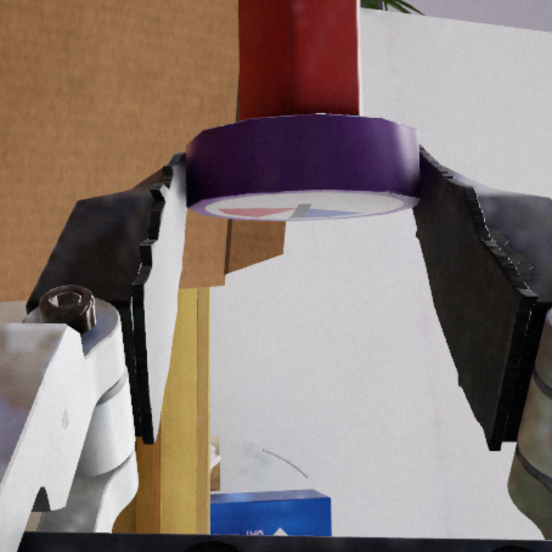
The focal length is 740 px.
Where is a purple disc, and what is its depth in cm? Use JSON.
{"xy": [274, 184], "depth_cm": 10.6}
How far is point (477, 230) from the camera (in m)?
0.089
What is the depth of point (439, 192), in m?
0.107
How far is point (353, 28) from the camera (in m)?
0.118
